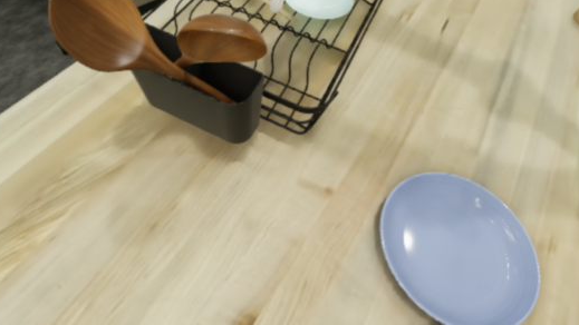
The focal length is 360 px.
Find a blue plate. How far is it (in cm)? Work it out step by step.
Pixel: (489, 254)
Opposite edges: (382, 248), (534, 248)
Size in pixels = 534 - 382 = 152 px
Real size ≈ 17.0 cm
Depth = focal length · real size / size in pixels = 360 · 17.0 / 152 = 40.3 cm
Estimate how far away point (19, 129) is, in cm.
44.7
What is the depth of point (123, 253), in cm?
37.7
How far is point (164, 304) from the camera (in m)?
0.353
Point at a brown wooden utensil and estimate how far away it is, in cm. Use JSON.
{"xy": [209, 35], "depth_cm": 29.4}
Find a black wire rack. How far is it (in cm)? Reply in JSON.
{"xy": [322, 107], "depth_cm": 38.8}
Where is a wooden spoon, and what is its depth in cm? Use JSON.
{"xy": [123, 37], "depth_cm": 31.3}
